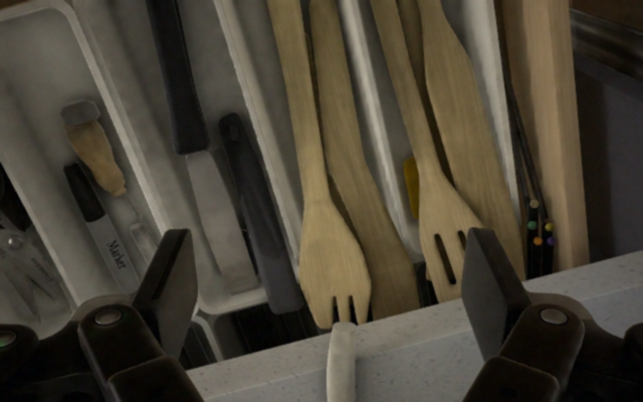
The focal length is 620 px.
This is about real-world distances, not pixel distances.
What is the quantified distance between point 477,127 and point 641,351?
0.399m

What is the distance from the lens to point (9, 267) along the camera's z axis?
53.0 centimetres

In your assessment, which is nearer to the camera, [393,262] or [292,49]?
[292,49]

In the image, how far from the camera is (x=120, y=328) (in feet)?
0.386

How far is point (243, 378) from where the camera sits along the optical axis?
1.474ft

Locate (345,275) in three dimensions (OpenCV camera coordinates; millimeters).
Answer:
(20, 63, 519)

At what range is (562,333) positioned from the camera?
11.6 centimetres

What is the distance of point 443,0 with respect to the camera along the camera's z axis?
19.31 inches

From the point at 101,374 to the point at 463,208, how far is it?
42.6 cm

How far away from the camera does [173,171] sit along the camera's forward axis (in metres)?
0.529

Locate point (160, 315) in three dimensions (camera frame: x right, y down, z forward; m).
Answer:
(-0.034, 0.024, 0.132)

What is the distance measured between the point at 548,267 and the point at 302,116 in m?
0.253

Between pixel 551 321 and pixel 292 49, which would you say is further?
pixel 292 49

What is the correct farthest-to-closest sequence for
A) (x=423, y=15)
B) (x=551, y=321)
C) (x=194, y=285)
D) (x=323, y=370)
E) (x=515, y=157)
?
(x=515, y=157) > (x=423, y=15) > (x=323, y=370) > (x=194, y=285) > (x=551, y=321)

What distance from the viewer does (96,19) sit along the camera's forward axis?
0.443 meters

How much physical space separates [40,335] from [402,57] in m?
0.404

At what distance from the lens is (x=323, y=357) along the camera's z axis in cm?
44.7
